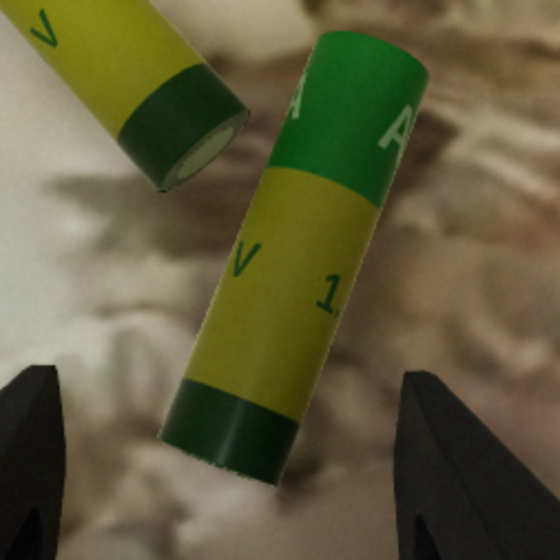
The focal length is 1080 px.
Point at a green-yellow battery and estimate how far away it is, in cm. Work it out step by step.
Location: (218, 388)
Endpoints: (215, 466), (385, 42)
Span in the image = sqrt((385 - 215)**2 + (466 - 42)**2) = 457 px
Real span ~ 4.9 cm
Depth = focal length * real span / span in the image = 1080 * 4.9 / 457 = 11.6 cm
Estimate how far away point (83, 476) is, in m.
0.123
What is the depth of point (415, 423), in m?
0.104
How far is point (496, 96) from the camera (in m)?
0.132
